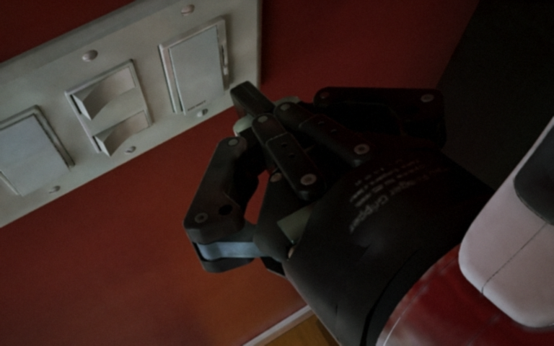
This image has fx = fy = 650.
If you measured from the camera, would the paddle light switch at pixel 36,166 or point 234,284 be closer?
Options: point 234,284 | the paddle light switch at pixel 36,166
the paddle light switch at pixel 36,166

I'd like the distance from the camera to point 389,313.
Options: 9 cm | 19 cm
19 cm

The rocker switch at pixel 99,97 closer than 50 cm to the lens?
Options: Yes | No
Yes

